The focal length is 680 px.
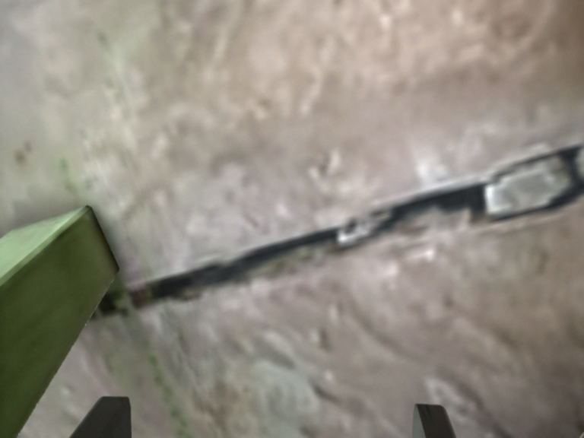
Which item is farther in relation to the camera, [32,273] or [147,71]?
[147,71]

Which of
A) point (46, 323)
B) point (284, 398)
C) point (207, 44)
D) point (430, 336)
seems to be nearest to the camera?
point (46, 323)

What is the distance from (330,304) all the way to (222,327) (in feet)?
0.161

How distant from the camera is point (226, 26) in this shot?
0.826 ft

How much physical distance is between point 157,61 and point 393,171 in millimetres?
100

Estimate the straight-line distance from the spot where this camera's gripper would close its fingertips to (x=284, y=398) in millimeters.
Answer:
150

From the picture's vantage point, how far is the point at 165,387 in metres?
0.315

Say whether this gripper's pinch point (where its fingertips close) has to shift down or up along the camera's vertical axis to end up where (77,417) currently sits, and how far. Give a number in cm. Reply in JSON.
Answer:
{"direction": "down", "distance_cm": 4.6}

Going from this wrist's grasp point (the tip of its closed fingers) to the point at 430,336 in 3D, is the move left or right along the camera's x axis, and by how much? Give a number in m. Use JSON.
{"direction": "right", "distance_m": 0.063}

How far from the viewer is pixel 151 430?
0.325m

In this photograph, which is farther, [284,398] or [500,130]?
[284,398]

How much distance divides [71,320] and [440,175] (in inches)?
5.82

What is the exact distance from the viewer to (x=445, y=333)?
0.287 meters

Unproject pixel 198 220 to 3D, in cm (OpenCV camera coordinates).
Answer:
(-3.9, 0.0, 28.2)

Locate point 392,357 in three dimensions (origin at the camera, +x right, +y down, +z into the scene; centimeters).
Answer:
(4.3, 5.9, 29.4)

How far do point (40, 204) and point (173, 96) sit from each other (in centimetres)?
7.7

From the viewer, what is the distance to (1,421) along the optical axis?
0.201m

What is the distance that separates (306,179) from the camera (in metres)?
0.270

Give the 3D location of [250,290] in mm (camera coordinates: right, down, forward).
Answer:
(-18, 30, 291)

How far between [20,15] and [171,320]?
5.44 inches

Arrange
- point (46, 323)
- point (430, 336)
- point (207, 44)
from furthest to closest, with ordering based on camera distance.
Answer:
point (430, 336), point (207, 44), point (46, 323)

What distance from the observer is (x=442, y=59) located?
24.6cm

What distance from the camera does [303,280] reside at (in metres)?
0.286

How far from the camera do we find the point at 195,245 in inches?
11.28

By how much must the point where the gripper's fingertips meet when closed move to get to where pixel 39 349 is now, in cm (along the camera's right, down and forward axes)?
(-7.9, -0.6, 6.5)

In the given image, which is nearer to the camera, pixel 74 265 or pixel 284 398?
pixel 74 265

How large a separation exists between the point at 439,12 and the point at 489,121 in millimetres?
44
